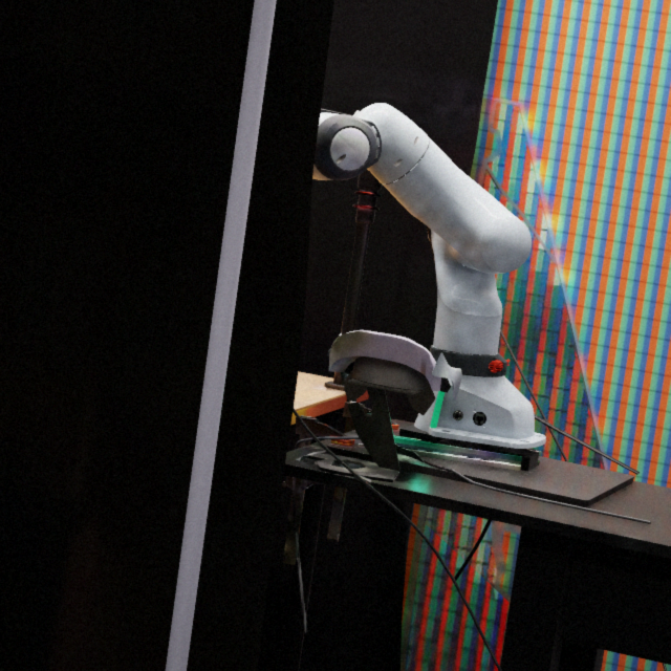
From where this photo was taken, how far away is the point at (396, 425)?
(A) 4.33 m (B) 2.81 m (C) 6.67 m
A
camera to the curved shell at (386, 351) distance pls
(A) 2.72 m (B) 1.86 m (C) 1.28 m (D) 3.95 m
D
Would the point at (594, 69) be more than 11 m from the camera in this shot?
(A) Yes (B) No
B
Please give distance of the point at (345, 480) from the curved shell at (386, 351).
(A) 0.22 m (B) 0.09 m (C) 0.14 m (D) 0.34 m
A
